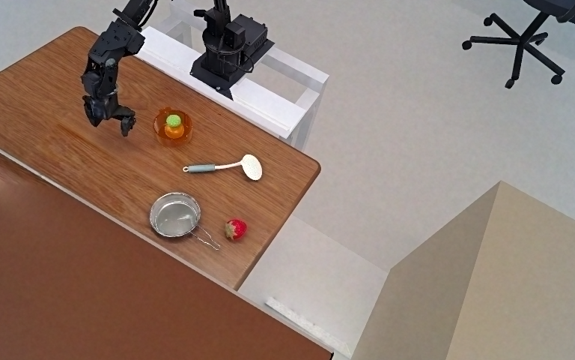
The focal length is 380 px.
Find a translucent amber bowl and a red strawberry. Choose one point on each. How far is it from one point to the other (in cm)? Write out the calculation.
Translucent amber bowl: at (162, 139), depth ≈ 82.1 cm
Red strawberry: at (237, 226), depth ≈ 73.2 cm
Difference across the image ≈ 24.9 cm
Depth difference = 82.1 - 73.2 = 8.9 cm
Total distance = √(difference across the image² + depth difference²) = √(24.9² + 8.9²) = 26.4 cm
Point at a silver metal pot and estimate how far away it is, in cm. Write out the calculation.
Position in the image: (164, 219)
Edge pixels: (183, 237), (192, 197)
Span in the image = √((192 - 183)² + (237 - 197)²) = 41 px
True span ≈ 8.3 cm
Depth = focal length · true span / span in the image = 380 · 8.3 / 41 = 76.9 cm
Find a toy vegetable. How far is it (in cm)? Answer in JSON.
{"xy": [173, 132], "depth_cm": 84.3}
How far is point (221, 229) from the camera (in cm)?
76.7
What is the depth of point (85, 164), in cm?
79.4
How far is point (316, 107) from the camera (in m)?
1.107
